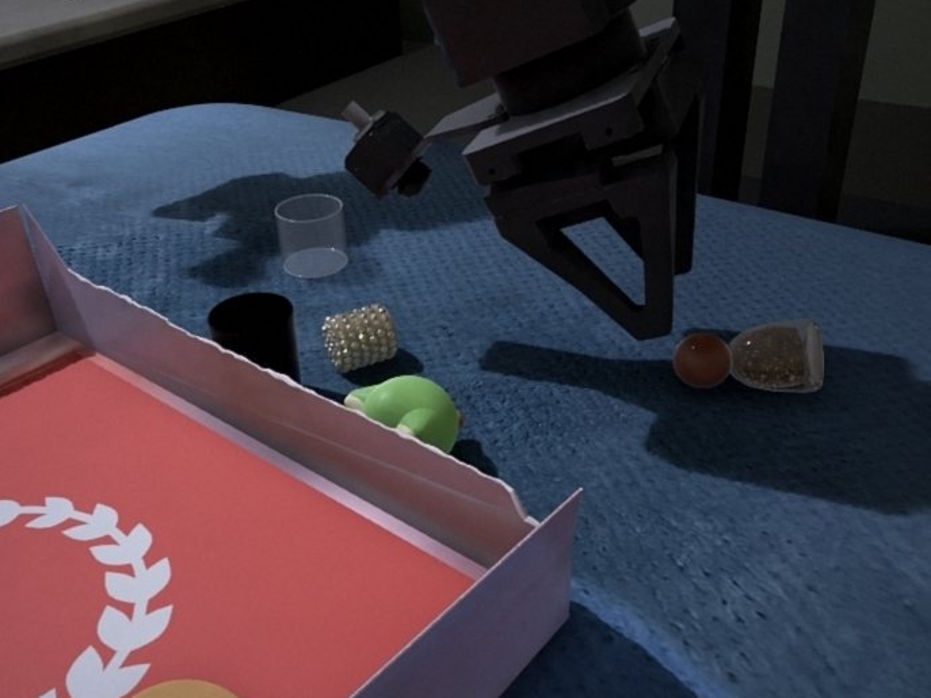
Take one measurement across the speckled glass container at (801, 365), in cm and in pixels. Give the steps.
True span ~ 2.9 cm
Edges: (775, 321), (775, 391)
Span in pixels = 391 - 321 = 70 px
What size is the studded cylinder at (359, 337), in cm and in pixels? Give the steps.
True span ~ 3.5 cm
Edges: (325, 348), (394, 327)
Span in pixels = sqrt((394 - 325)**2 + (348 - 327)**2) = 72 px
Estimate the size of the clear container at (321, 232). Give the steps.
True span ~ 3.6 cm
Edges: (279, 240), (345, 231)
Span in pixels = sqrt((345 - 279)**2 + (240 - 231)**2) = 67 px
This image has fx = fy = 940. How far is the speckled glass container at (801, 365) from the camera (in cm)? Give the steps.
Distance from the camera = focal length * true span / span in pixels = 940 * 2.9 / 70 = 38.9 cm
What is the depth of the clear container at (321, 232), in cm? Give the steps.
Distance from the camera = focal length * true span / span in pixels = 940 * 3.6 / 67 = 50.5 cm
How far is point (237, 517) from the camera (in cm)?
34.5
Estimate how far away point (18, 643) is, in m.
0.300
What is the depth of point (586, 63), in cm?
33.1
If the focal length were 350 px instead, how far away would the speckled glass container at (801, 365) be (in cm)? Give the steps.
Distance from the camera = focal length * true span / span in pixels = 350 * 2.9 / 70 = 14.5 cm
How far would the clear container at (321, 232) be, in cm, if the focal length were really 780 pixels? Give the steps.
Distance from the camera = focal length * true span / span in pixels = 780 * 3.6 / 67 = 41.9 cm
